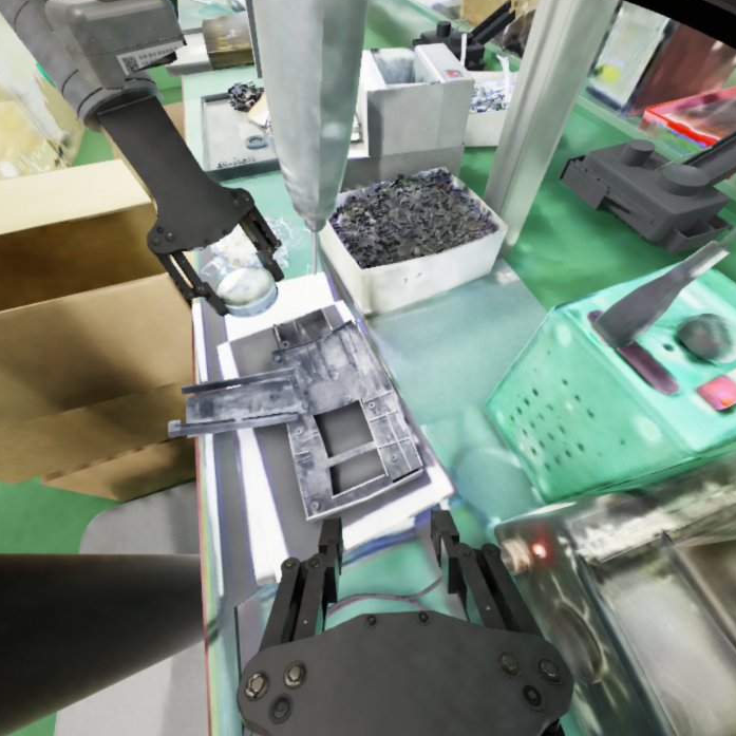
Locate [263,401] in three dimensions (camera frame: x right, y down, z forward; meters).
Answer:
(-0.090, 0.029, 0.272)

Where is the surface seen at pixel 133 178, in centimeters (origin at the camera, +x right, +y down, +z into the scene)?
(-40.5, -32.5, 54.0)

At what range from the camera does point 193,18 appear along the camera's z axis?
1.057 meters

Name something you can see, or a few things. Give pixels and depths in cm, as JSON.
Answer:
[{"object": "green box", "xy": [694, 327], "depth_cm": 16.1}, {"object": "round disc", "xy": [246, 283], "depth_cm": 28.6}, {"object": "flat rectangular sheet", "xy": [231, 571], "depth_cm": 24.2}]

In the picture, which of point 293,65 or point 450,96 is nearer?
point 293,65

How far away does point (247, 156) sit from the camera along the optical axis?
554mm

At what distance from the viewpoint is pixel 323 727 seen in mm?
78

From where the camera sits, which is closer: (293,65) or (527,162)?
(293,65)

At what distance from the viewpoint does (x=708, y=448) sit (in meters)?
0.143

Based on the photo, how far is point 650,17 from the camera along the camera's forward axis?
51.7cm

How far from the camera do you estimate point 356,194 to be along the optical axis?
394 mm

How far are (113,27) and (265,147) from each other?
1.734ft

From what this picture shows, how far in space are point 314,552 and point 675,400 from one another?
0.242 m

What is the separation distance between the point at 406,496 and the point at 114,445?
0.706 m

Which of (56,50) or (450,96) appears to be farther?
(450,96)

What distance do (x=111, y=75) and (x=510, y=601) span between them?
0.830ft

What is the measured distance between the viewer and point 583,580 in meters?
0.162

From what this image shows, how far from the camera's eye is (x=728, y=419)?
14.7 centimetres
